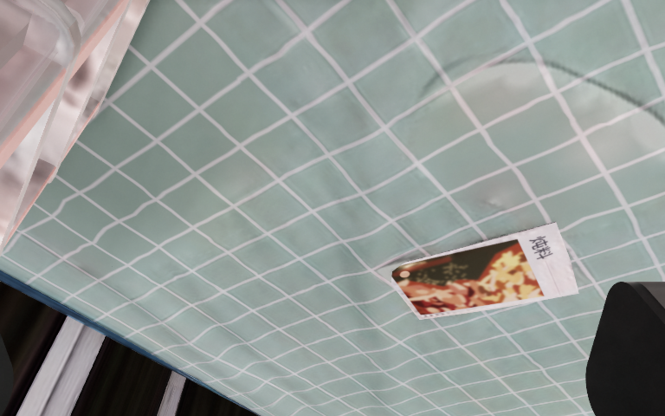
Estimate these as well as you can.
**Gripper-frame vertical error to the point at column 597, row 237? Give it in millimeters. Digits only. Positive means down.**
148

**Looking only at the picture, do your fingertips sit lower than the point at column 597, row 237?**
yes

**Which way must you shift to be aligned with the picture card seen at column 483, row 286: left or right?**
right

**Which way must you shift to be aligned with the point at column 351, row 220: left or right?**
right

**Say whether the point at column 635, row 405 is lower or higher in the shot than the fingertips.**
lower

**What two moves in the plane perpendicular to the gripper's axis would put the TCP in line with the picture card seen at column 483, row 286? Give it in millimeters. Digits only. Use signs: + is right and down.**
(132, 211)

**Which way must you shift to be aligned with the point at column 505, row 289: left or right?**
right

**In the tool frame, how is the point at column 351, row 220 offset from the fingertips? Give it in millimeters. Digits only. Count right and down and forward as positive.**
(19, 140, 285)

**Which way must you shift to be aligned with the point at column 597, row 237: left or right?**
right

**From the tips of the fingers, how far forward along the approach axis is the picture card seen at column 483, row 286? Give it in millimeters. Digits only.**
300

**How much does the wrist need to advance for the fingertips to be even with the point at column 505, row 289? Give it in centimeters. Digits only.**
29.9

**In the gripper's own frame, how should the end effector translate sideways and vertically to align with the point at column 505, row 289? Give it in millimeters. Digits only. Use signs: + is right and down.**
(150, 214)

